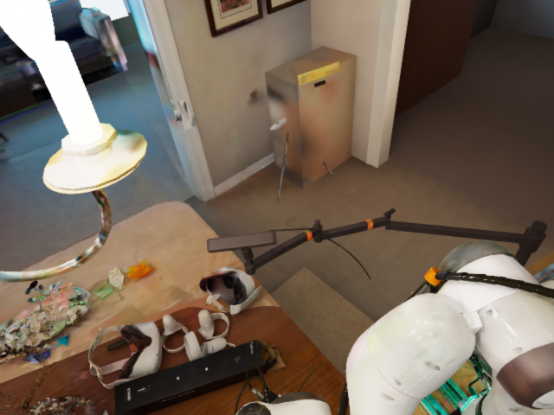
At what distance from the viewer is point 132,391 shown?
1079mm

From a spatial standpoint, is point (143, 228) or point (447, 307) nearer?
point (447, 307)

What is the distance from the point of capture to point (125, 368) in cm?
110.0

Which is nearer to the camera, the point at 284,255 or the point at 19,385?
the point at 19,385

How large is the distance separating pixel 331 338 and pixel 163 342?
109.8 centimetres

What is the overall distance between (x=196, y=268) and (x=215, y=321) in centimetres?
26.1

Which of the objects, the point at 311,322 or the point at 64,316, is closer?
the point at 64,316

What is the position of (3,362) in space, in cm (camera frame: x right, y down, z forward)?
(-91.9, 52.1, 124.7)

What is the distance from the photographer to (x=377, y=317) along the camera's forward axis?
2.12 meters

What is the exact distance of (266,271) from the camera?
2.43 metres

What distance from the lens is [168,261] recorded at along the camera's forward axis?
4.985ft

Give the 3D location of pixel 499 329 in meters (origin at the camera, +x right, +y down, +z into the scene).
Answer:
(0.262, 0.144, 0.436)

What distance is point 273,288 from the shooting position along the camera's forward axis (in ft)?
7.65

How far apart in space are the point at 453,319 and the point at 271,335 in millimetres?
884

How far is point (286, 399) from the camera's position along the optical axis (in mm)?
663

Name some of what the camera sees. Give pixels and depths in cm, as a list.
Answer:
- white vr headset (242, 284): 127.8 cm
- flowers (26, 326): 121.4 cm
- long black box (165, 390): 107.3 cm
- white vr controller (206, 325): 120.8 cm

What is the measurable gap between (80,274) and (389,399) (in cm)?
139.1

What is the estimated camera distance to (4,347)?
1.21m
